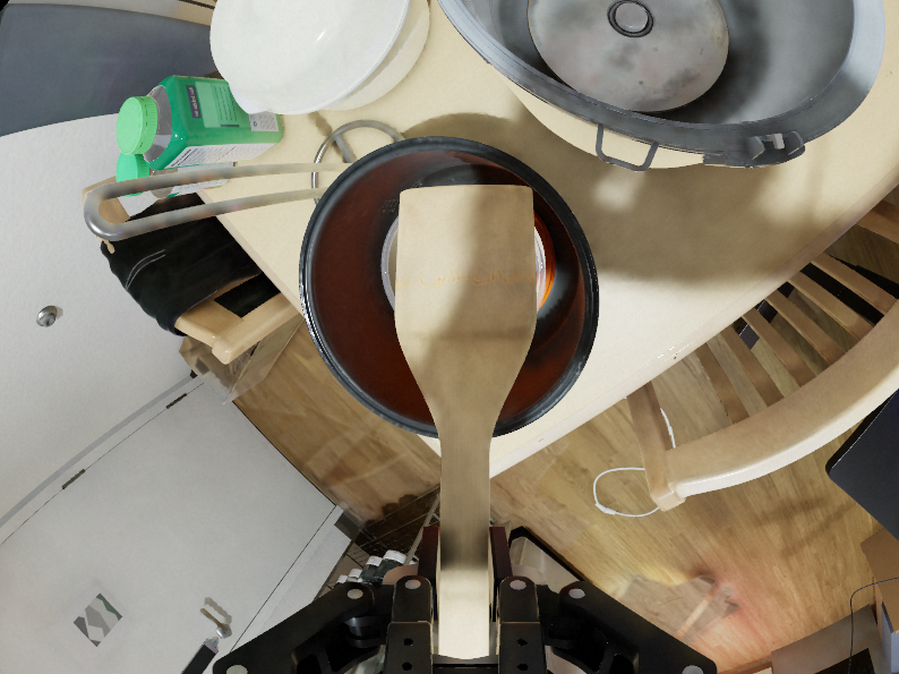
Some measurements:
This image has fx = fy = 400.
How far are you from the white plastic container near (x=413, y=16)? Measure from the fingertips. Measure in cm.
42.0 cm

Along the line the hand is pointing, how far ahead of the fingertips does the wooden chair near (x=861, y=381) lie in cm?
10.6 cm

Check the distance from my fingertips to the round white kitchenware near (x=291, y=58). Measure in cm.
35.6 cm

